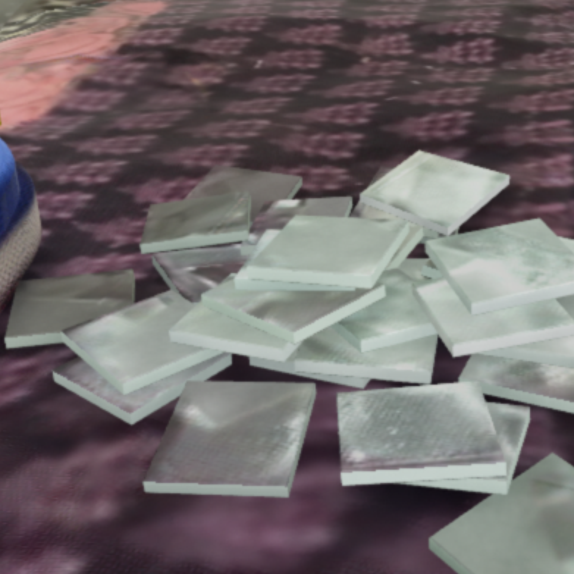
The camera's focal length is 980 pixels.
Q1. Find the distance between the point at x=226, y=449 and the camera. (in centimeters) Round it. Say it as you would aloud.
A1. seventeen centimetres

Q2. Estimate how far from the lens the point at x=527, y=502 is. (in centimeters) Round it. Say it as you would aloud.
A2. fifteen centimetres

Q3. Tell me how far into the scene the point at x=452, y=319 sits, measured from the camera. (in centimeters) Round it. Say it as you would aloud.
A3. nineteen centimetres

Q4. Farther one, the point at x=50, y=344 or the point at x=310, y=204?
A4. the point at x=310, y=204

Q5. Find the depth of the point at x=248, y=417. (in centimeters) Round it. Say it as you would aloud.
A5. eighteen centimetres

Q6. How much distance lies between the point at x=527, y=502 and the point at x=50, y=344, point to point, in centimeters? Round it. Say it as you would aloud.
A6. eleven centimetres

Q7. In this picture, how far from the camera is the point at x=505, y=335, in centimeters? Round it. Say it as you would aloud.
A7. eighteen centimetres

